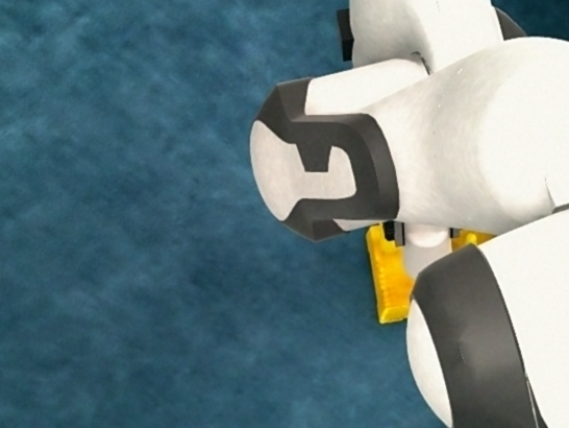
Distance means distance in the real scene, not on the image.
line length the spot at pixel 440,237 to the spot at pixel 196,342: 0.21m
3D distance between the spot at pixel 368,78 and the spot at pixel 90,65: 0.56m
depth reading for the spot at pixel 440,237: 2.26m
